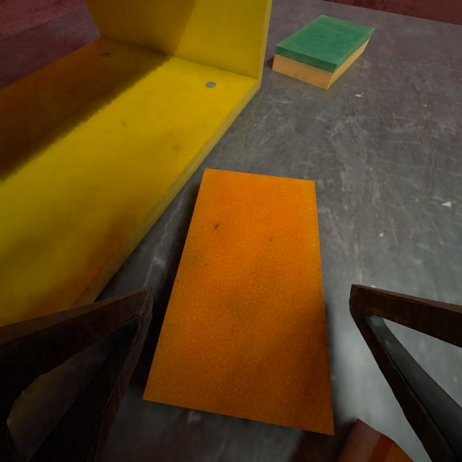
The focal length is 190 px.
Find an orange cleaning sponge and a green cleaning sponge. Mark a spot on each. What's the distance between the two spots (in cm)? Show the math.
Orange cleaning sponge: pixel (205, 360), depth ~ 7.6 cm
Green cleaning sponge: pixel (321, 63), depth ~ 19.2 cm
Difference in the image plane ~ 24.0 cm
Depth difference = 19.2 - 7.6 = 11.6 cm
Total distance = sqrt(difference in the image plane**2 + depth difference**2) = sqrt(24.0**2 + 11.6**2) = 26.7 cm
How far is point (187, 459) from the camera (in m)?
0.08
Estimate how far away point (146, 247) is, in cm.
12.0
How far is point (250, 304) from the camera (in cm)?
8.5
